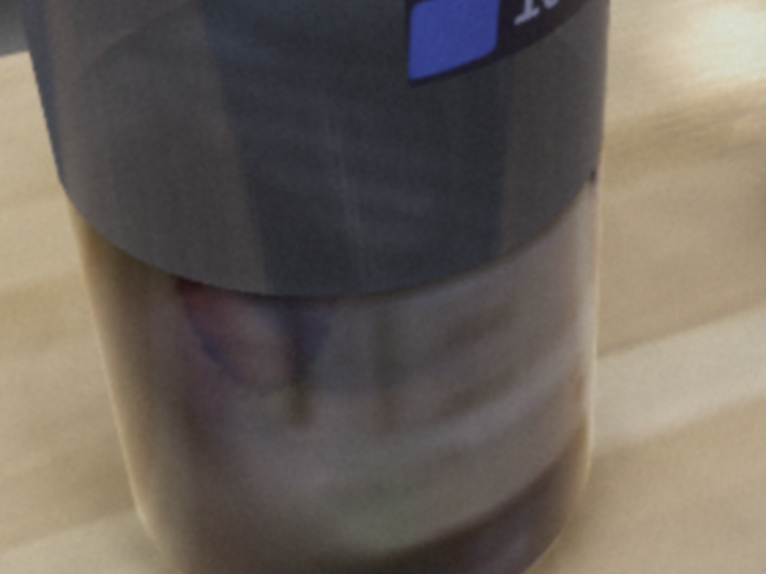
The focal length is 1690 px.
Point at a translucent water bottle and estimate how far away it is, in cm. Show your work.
Pixel: (395, 422)
Edge pixels: (51, 146), (603, 146)
Size in pixels = 603 − 51 = 552 px
Physical size ≈ 8.3 cm
Depth = focal length × physical size ÷ size in pixels = 1690 × 8.3 ÷ 552 = 25.4 cm
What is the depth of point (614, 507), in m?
0.337
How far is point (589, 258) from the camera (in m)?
0.286
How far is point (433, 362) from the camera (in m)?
0.264
